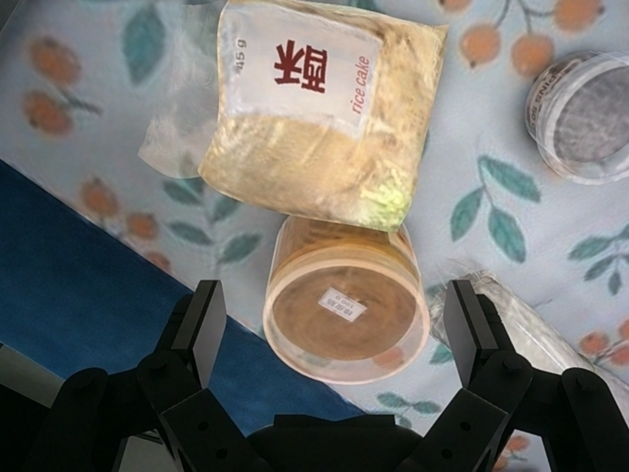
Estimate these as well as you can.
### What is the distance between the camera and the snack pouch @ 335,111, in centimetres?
about 16.4 centimetres

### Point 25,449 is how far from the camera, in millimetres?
about 1392 millimetres

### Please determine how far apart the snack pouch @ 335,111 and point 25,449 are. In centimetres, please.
about 166.4 centimetres

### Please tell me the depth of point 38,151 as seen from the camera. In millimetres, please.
about 248 millimetres

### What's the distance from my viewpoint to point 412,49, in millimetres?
about 189 millimetres

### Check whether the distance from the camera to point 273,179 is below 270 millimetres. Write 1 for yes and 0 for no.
1

